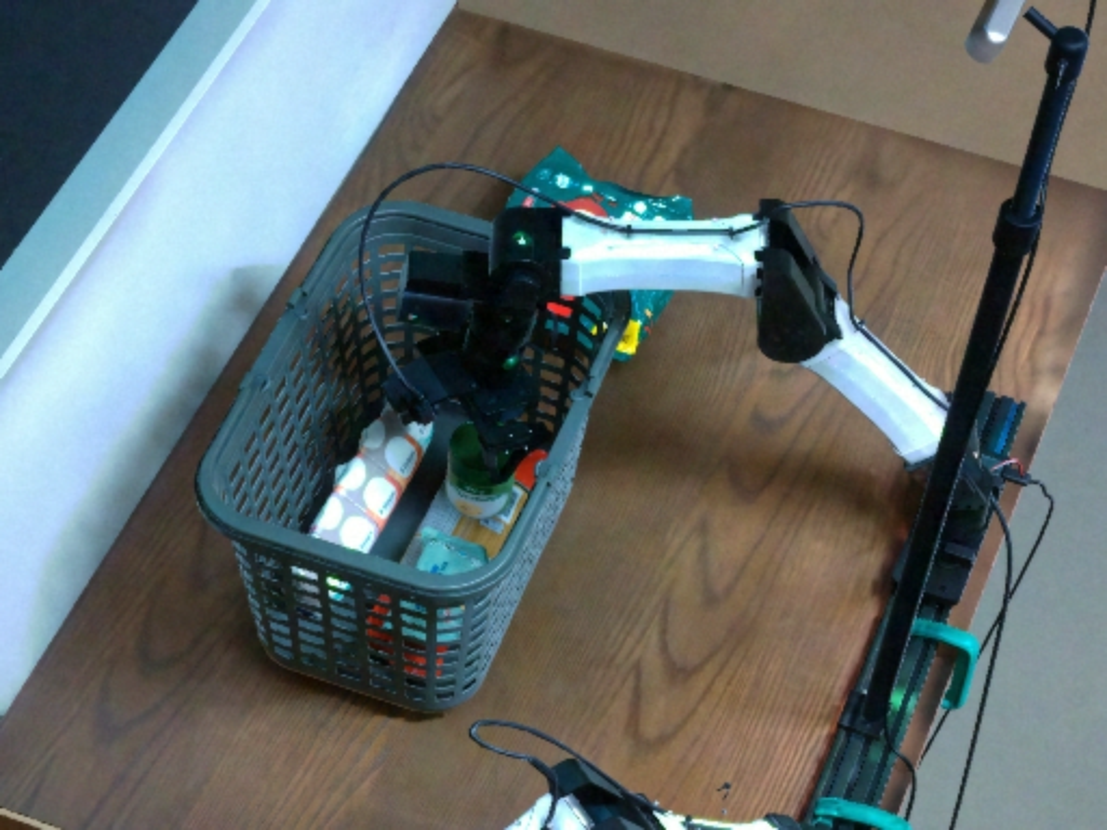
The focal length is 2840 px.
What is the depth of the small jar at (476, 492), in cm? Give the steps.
Actual size ≈ 6.4 cm
Edges: (445, 487), (509, 499)
Apparent size = sqrt((509 - 445)^2 + (499 - 487)^2) = 65 px
Depth = focal length * actual size / apparent size = 2840 * 6.4 / 65 = 279.6 cm
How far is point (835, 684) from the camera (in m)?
2.747
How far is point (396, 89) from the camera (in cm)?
325.7
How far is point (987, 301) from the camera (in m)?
2.229
